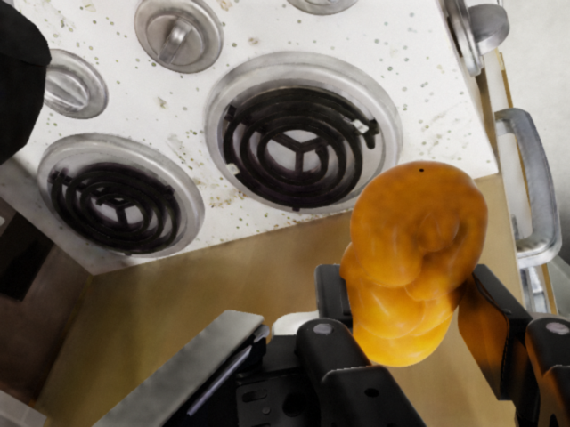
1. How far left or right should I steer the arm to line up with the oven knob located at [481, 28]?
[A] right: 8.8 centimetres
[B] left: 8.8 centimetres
[A] right: 8.8 centimetres
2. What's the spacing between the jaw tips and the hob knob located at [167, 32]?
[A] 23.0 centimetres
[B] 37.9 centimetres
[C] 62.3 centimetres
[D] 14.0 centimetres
[A] 23.0 centimetres
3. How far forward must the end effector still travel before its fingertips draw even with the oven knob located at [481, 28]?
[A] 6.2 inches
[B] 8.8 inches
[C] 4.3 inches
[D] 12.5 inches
[B] 8.8 inches
